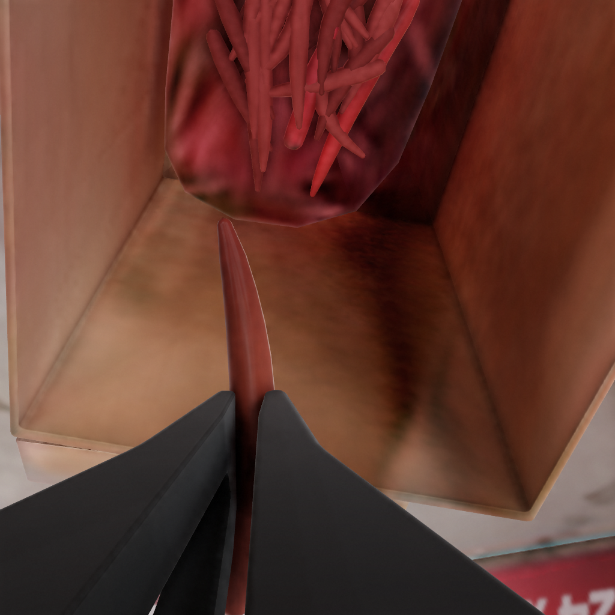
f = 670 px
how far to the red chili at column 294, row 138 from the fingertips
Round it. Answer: 22 cm
